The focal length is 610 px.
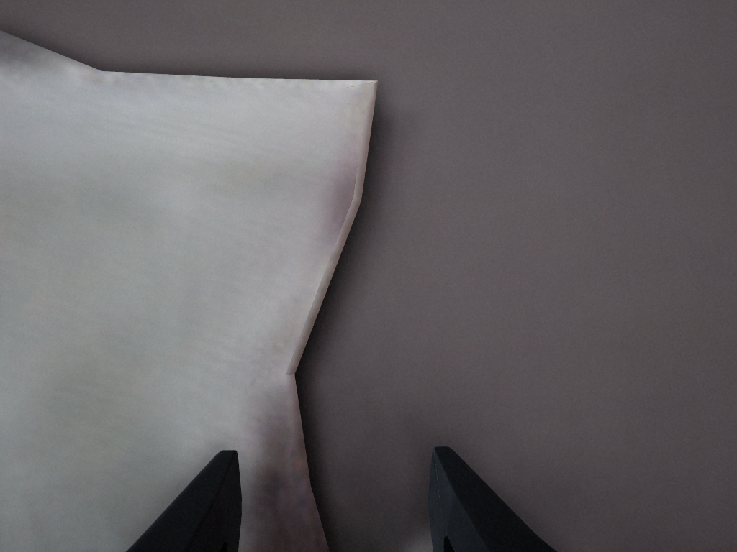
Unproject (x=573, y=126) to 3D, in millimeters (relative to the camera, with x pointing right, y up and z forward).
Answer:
(48, 35, 141)

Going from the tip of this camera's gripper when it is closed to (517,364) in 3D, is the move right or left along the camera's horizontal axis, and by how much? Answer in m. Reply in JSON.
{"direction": "right", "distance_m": 0.040}

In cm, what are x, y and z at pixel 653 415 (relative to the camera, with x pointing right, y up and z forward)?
(6.9, -3.4, 14.7)

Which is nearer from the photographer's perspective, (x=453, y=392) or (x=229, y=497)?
(x=229, y=497)

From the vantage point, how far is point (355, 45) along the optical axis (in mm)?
131

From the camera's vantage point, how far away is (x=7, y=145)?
109 millimetres

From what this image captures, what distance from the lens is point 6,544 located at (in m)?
0.107

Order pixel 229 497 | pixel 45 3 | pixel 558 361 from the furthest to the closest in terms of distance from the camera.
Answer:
pixel 558 361 → pixel 45 3 → pixel 229 497

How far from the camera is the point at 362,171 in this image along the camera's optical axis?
0.122 metres

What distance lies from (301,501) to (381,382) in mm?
30

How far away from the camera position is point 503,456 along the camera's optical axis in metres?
0.140

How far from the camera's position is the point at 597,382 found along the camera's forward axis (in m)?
0.144

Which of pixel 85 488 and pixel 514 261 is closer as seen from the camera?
pixel 85 488

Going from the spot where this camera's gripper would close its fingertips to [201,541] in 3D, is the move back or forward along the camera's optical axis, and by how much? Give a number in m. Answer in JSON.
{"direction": "back", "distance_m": 0.031}

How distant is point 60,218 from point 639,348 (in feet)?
0.425

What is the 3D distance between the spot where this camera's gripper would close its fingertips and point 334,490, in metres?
0.026

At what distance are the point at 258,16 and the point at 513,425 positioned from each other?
0.106 metres

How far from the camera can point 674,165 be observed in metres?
0.147

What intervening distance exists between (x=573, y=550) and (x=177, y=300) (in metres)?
0.108

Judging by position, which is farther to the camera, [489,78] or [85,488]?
[489,78]

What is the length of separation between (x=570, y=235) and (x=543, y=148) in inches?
0.84

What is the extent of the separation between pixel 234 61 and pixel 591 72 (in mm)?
81

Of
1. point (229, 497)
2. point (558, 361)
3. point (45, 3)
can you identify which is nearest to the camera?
point (229, 497)

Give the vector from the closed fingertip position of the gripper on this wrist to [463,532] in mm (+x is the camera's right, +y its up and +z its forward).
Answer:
(19, 0, -25)

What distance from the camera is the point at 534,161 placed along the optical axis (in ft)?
0.458

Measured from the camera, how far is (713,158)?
14.9cm

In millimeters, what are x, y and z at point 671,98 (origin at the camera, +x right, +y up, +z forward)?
(73, 43, 146)
